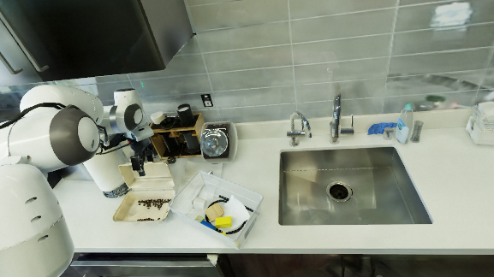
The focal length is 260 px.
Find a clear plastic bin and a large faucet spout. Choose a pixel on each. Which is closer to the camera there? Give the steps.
Clear plastic bin: at (193, 189), depth ≈ 110.8 cm
Large faucet spout: at (337, 111), depth ≈ 98.3 cm
Comparison: 98.3 < 110.8
Closer: large faucet spout
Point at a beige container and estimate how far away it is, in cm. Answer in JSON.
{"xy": [151, 191], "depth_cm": 117.3}
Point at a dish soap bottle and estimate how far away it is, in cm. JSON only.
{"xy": [403, 120], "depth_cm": 117.7}
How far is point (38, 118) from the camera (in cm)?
47.2
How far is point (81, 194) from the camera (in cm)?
126.7
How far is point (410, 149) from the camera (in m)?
1.208
